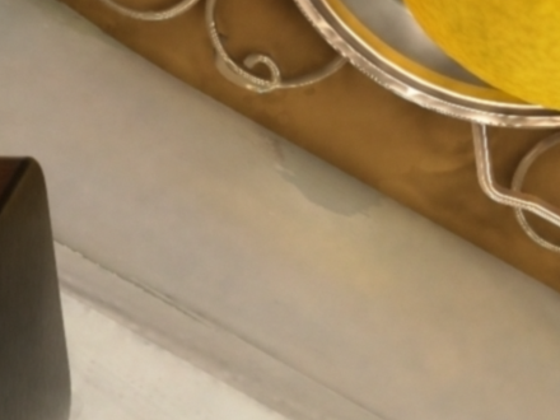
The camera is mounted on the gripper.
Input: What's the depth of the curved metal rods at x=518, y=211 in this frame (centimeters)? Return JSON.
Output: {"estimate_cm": 25.3}
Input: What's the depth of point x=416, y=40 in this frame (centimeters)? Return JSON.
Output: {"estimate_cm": 22.2}
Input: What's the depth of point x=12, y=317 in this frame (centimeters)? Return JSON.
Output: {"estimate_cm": 7.3}
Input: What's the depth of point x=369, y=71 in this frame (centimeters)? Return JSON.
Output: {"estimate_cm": 21.3}
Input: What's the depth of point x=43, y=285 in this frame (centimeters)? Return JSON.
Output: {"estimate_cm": 8.0}
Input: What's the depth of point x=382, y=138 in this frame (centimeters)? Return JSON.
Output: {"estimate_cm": 25.2}
